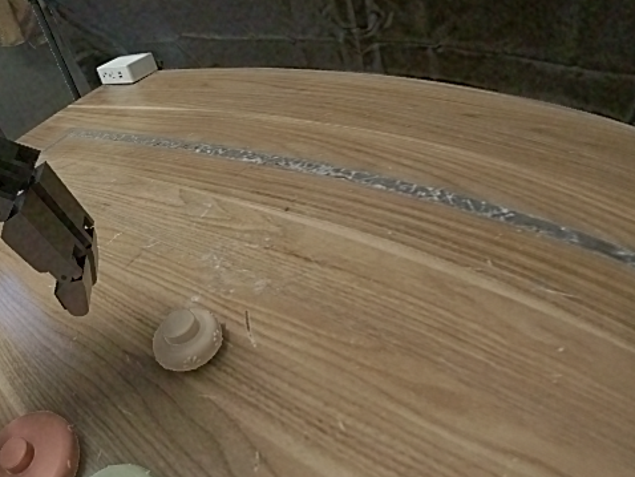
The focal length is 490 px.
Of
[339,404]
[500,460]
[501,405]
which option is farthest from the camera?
[339,404]

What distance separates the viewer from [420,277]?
0.354 metres

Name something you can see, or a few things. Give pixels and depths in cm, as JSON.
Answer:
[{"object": "white power outlet box", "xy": [136, 64], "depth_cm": 96.2}]

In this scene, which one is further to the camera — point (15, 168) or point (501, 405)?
point (501, 405)

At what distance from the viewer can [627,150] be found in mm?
453

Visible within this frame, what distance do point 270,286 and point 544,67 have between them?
0.435 meters

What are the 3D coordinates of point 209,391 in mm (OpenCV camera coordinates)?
(-71, 99, 303)

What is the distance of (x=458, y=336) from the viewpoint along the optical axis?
0.304m

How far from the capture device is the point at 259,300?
363 millimetres

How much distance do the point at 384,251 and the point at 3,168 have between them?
275mm

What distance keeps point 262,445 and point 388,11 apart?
1.889 ft

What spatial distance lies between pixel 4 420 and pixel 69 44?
1.013 meters

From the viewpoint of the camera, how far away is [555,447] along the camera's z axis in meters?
0.231

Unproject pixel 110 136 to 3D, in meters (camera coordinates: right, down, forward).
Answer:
(-0.328, -0.178, 0.740)

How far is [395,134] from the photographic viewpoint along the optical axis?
536 millimetres

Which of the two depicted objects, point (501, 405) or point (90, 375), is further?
point (90, 375)

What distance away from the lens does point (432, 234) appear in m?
0.390

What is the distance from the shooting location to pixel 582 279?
0.325 m
